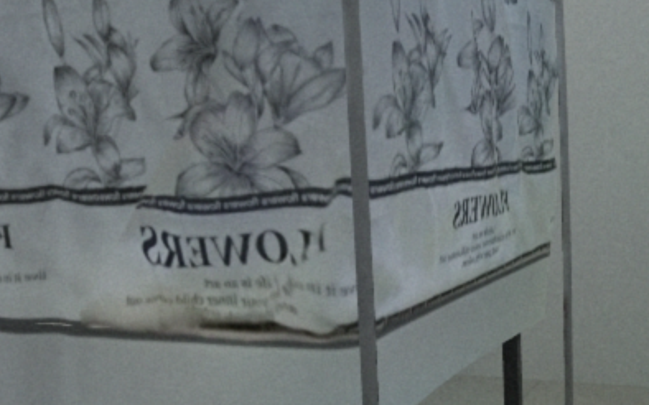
distance the point at [364, 369] and the point at [511, 349]
Answer in cm. Just the number.
101.5
dist the point at [358, 213] to the point at [364, 302]? Answer in cm. Just the number.
10.2
please estimate depth for the point at [358, 213]
Answer in cm. Just the number.
100.1
Work out whether the point at [511, 349] or the point at [353, 165] is the more distant one.
point at [511, 349]
Depth reading at the point at [366, 353]? Answer in cm. Just the number.
100.9
